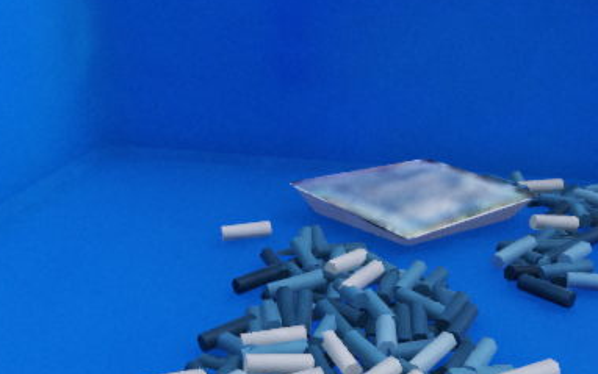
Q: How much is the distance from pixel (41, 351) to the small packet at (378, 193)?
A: Roughly 2.5 inches.
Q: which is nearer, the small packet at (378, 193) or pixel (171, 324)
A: Pixel (171, 324).
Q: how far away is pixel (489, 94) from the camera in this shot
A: Roughly 6.2 inches.
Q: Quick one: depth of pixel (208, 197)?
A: Roughly 6.2 inches.
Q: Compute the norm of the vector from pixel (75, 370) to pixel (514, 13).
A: Roughly 4.1 inches.
